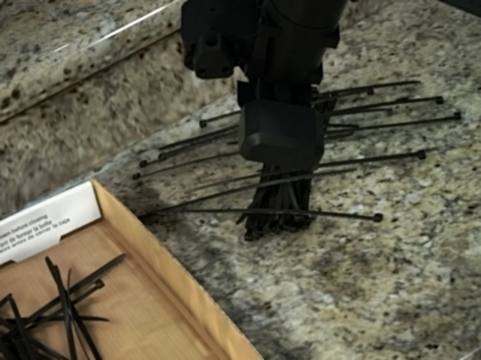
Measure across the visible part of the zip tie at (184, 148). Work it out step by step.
Physical size: about 7.0 cm
Edges: (157, 159), (234, 131)
Size in pixels = sqrt((234 - 157)^2 + (159 - 131)^2) = 82 px
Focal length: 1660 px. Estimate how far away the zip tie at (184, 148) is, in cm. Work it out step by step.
Depth = focal length * physical size / size in pixels = 1660 * 7.0 / 82 = 141.7 cm
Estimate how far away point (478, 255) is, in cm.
120.5
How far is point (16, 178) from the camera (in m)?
1.45
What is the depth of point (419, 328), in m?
1.15
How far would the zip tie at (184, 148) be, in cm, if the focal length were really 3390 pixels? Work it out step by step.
Depth = focal length * physical size / size in pixels = 3390 * 7.0 / 82 = 289.4 cm
